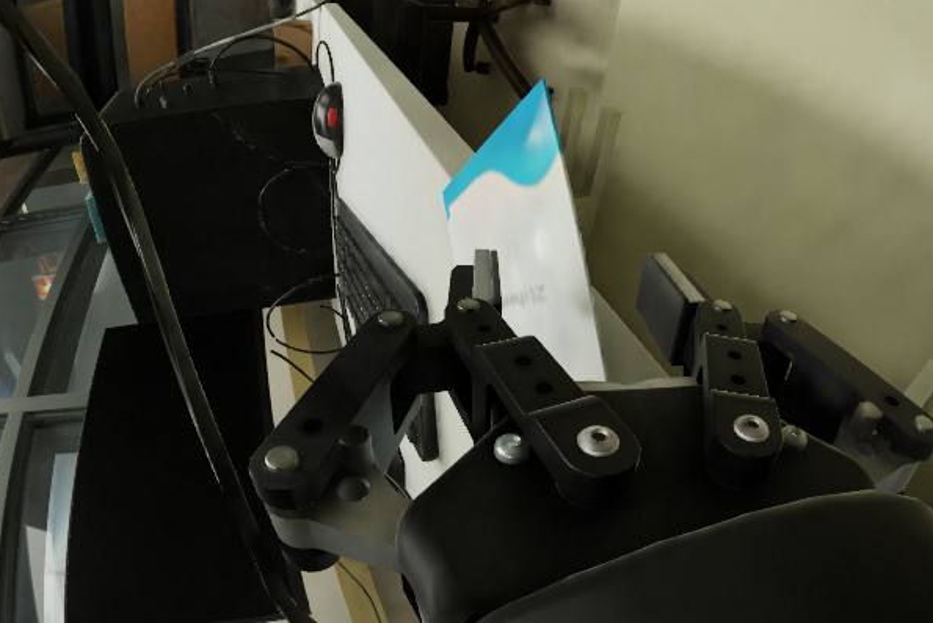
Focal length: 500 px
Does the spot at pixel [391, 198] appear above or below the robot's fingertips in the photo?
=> Above
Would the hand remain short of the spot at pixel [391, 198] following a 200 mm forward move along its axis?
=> Yes
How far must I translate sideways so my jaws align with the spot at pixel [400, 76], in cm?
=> Left: 10.7 cm
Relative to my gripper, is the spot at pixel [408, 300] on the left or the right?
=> Left
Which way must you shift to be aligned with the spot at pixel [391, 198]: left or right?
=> Left
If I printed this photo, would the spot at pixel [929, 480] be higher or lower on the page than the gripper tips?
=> Lower
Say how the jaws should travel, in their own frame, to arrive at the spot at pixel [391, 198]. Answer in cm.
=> Left: 10.9 cm; down: 4.8 cm; forward: 26.6 cm
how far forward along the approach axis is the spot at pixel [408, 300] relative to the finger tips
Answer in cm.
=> Approx. 18.5 cm
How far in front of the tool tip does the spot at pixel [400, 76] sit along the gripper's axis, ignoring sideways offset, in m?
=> Approx. 0.332 m
